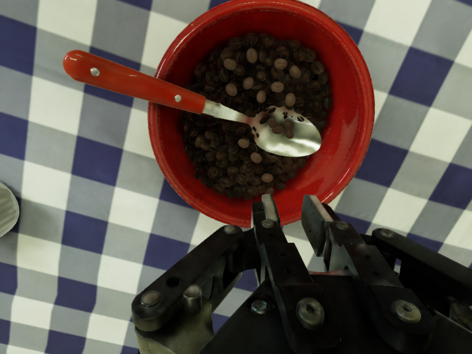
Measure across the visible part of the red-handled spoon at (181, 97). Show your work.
Real span ≈ 19.6 cm
Edges: (63, 58), (321, 144)
Span in pixels = √((321 - 63)² + (144 - 58)²) = 272 px
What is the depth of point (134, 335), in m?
0.317
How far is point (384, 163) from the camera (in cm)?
25.6
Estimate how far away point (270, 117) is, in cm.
22.7
